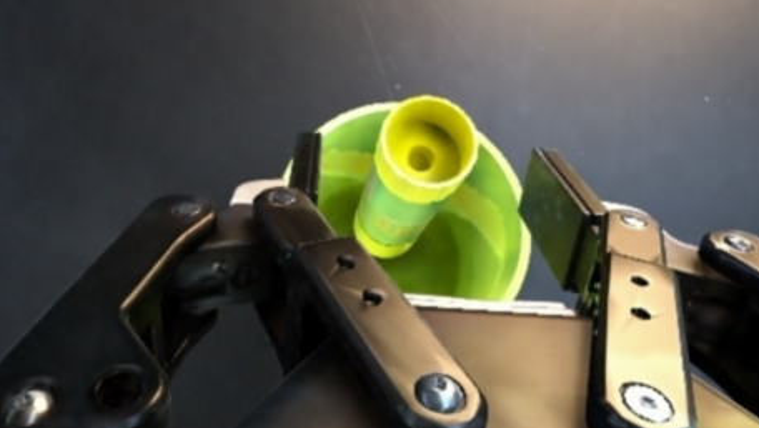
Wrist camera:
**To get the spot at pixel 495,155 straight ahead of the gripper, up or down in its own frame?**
down

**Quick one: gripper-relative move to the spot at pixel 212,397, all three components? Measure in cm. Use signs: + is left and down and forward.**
(8.1, 13.3, 3.9)

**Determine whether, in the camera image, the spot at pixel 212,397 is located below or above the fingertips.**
below

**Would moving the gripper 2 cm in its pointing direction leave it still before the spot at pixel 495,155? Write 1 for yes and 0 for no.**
1

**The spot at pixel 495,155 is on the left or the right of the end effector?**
right

